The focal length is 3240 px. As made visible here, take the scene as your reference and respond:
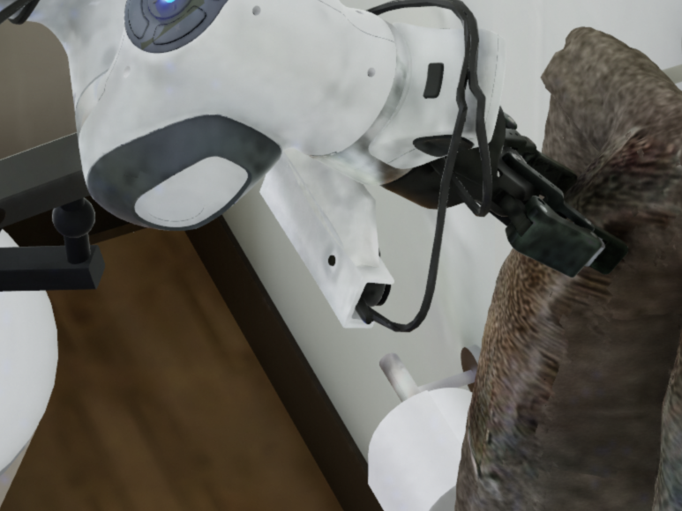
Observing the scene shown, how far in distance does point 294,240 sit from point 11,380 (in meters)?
1.02

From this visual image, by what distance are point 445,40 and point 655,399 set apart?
35.5cm

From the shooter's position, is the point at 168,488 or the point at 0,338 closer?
the point at 0,338

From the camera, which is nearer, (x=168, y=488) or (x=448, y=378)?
(x=448, y=378)

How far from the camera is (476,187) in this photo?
1.84 metres

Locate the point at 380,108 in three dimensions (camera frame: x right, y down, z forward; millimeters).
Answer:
(22, -80, 1770)

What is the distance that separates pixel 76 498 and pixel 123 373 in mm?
181

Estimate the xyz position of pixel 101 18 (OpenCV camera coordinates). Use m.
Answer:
(-0.134, -0.133, 1.812)

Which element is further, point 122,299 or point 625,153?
point 122,299

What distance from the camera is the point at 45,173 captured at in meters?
2.05

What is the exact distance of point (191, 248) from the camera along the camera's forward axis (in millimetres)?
3575

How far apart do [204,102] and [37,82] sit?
1.72m

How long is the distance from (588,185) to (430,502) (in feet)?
2.18

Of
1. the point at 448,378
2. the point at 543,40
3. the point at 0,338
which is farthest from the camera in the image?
the point at 0,338

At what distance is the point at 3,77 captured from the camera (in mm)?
3412

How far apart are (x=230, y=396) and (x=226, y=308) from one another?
0.13m

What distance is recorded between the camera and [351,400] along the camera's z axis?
314.3cm

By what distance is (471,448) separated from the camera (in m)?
2.12

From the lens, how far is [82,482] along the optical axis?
3324 millimetres

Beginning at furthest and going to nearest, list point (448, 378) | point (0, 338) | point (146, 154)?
1. point (0, 338)
2. point (448, 378)
3. point (146, 154)

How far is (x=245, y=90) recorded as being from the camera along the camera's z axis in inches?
68.06

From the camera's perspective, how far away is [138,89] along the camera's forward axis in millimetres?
1743

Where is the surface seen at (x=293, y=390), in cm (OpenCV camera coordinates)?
(-4.9, 13.9, 333.1)
